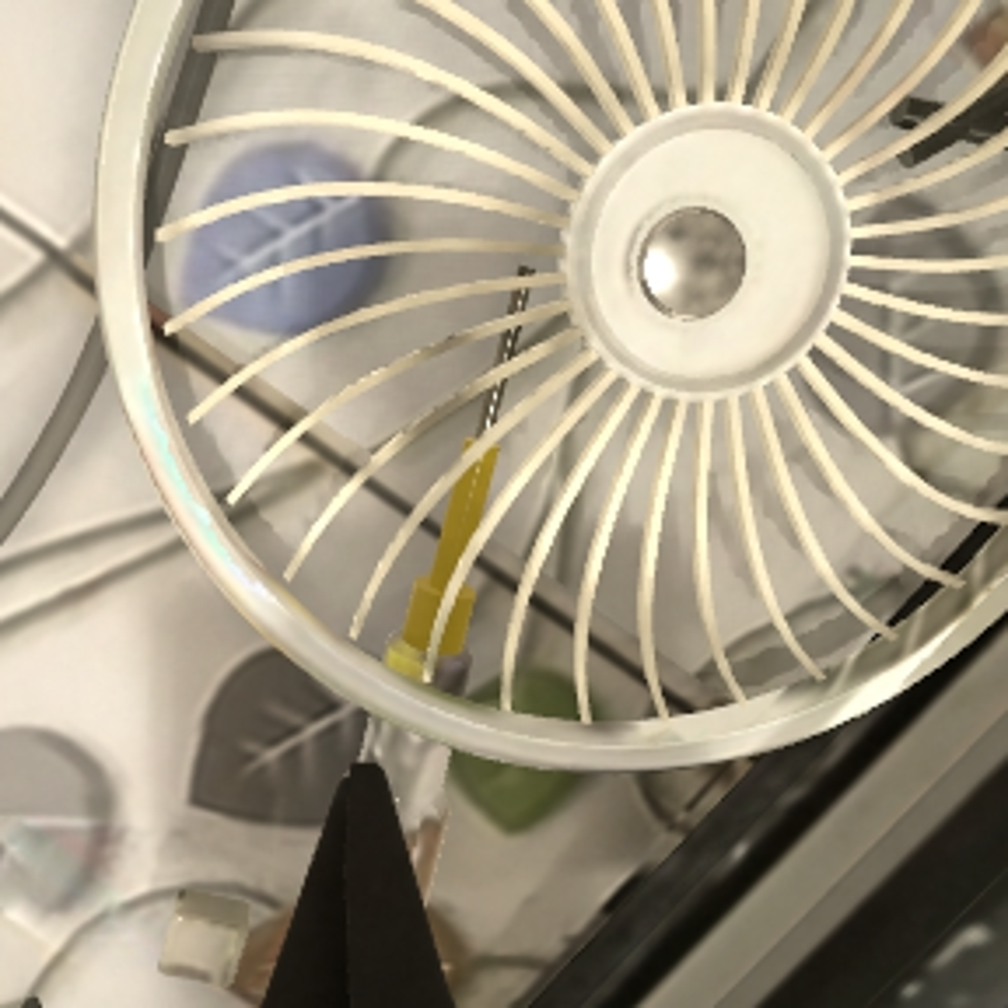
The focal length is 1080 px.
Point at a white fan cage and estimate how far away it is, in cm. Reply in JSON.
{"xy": [719, 243], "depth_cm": 17.2}
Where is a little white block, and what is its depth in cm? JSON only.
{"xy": [204, 943], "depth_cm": 23.6}
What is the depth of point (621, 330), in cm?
17.6
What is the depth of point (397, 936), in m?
0.089
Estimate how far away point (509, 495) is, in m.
0.183
